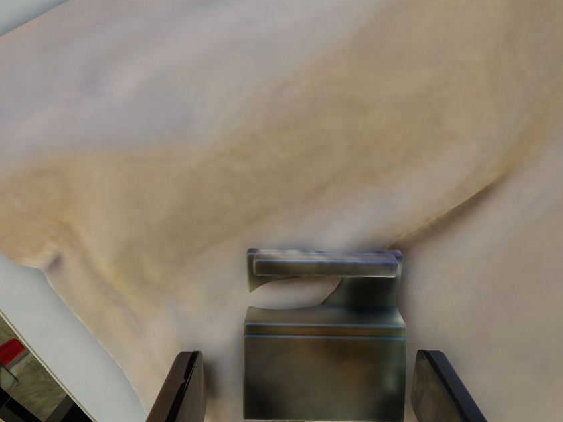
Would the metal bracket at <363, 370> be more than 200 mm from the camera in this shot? No
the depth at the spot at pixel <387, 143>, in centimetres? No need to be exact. 7 cm
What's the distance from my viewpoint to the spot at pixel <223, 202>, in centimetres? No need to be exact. 8 cm
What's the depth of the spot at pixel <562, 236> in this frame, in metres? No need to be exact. 0.08 m
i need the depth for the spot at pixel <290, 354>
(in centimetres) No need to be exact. 8 cm
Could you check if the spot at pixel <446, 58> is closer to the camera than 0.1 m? Yes
